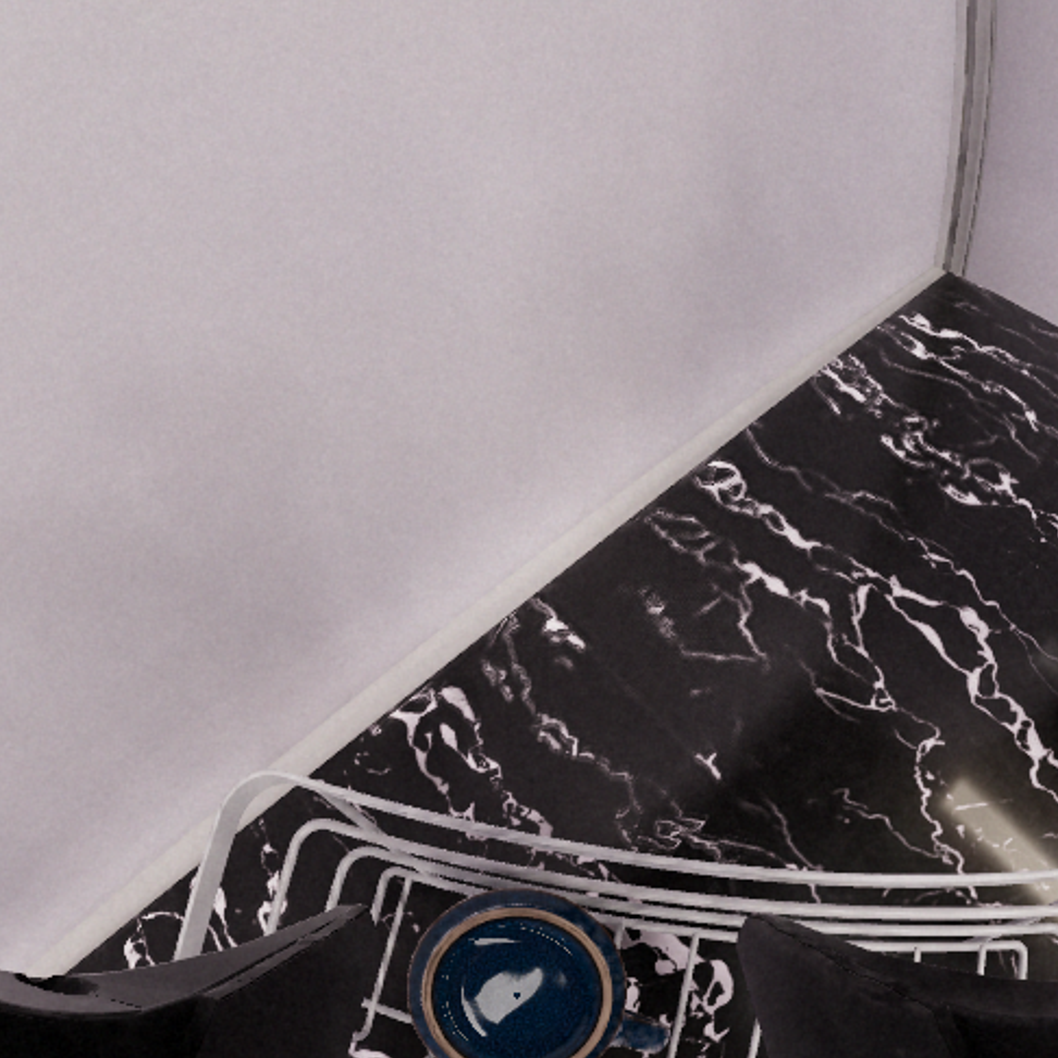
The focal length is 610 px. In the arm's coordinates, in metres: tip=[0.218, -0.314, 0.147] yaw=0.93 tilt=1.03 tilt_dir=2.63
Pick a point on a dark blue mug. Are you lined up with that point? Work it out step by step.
Dark blue mug: at (545, 982)
Where the gripper would land, going straight down: (600, 926)
Error right in the image ~ -0.013 m
Error up in the image ~ -0.016 m
Image right, in the arm's axes = (cos(yaw), sin(yaw)) = (cos(0.93), sin(0.93)) = (0.598, 0.802)
Image up, in the arm's axes = (-sin(yaw), cos(yaw)) = (-0.802, 0.598)
Move = error right * image right + error up * image up = -0.013 * (0.598, 0.802) + (-0.016) * (-0.802, 0.598) = (0.005, -0.020) m
Goal = tip + move = (0.218, -0.314) + (0.005, -0.020) = (0.223, -0.334) m
Length of the move = sqrt(0.005**2 + (-0.020)**2) = 0.021 m
Lined up (within 0.02 m)? 0.021 >= 0.02, so no
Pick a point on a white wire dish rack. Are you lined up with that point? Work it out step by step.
White wire dish rack: at (227, 830)
Where the gripper would land, going straight down: (600, 926)
Error right in the image ~ -0.116 m
Error up in the image ~ 0.022 m
Image right, in the arm's axes = (cos(yaw), sin(yaw)) = (cos(0.93), sin(0.93)) = (0.598, 0.802)
Image up, in the arm's axes = (-sin(yaw), cos(yaw)) = (-0.802, 0.598)
Move = error right * image right + error up * image up = -0.116 * (0.598, 0.802) + 0.022 * (-0.802, 0.598) = (-0.087, -0.080) m
Goal = tip + move = (0.218, -0.314) + (-0.087, -0.080) = (0.131, -0.394) m
Length of the move = sqrt((-0.087)**2 + (-0.080)**2) = 0.118 m
Lined up (within 0.02 m)? 0.118 >= 0.02, so no
